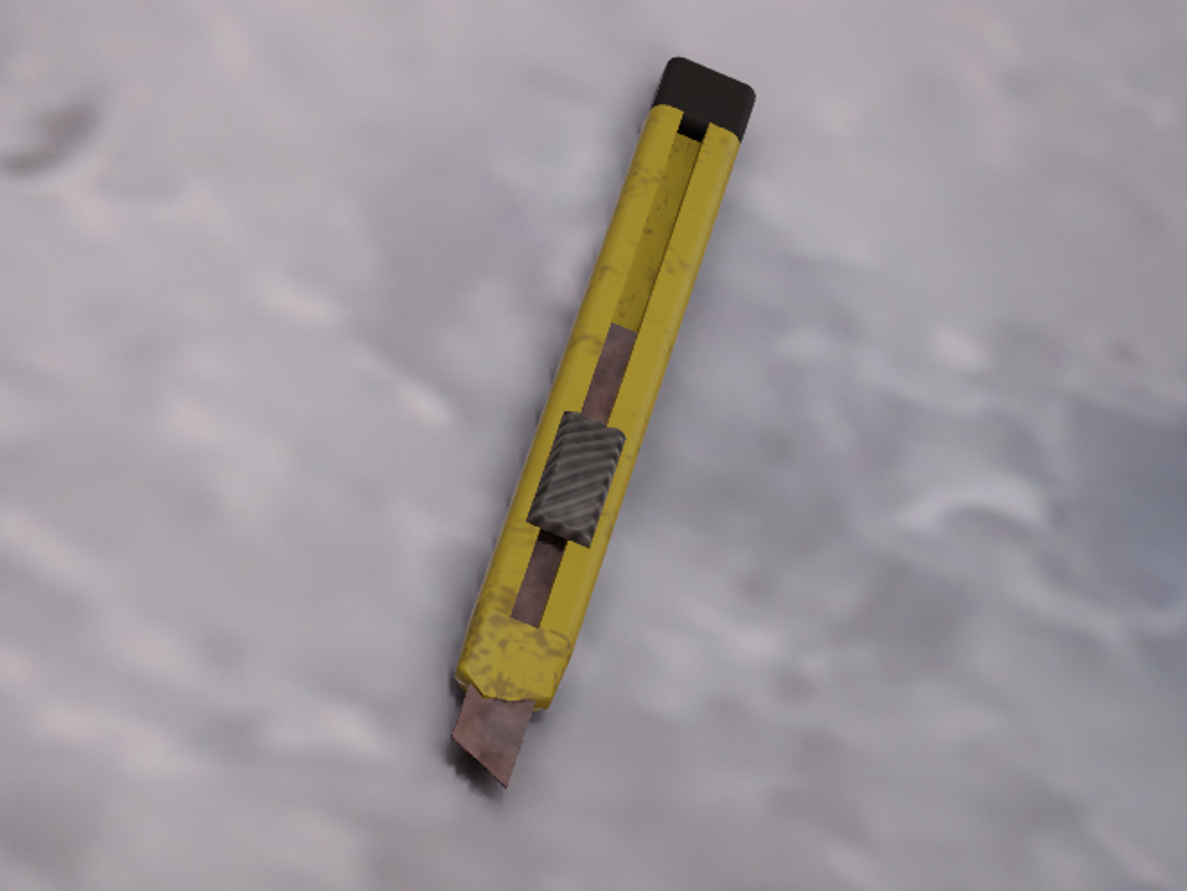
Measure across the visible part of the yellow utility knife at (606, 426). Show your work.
Real span ≈ 1.4 cm
Endpoints: (544, 404), (642, 439)
Apparent span = sqrt((642 - 544)^2 + (439 - 404)^2) = 104 px
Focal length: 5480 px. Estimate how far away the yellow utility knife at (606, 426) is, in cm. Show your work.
Depth = focal length * real span / apparent span = 5480 * 1.4 / 104 = 73.8 cm
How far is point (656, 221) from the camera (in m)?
0.760
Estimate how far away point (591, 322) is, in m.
0.738
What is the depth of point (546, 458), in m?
0.719
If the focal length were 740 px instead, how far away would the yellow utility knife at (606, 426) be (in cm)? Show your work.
Depth = focal length * real span / apparent span = 740 * 1.4 / 104 = 10.0 cm
